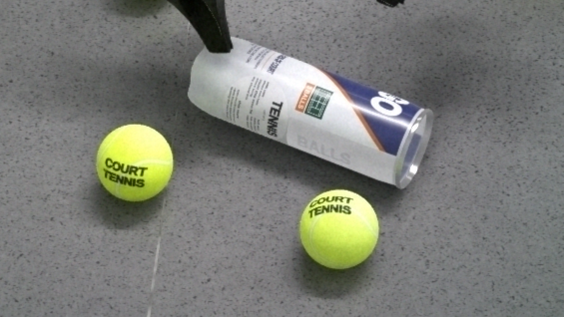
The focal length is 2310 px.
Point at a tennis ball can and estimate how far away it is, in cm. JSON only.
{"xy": [288, 118], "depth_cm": 202.3}
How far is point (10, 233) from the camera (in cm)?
202.0
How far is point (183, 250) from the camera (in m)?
2.00
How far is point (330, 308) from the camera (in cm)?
196.1
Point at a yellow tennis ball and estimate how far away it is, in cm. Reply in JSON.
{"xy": [354, 230], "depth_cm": 194.1}
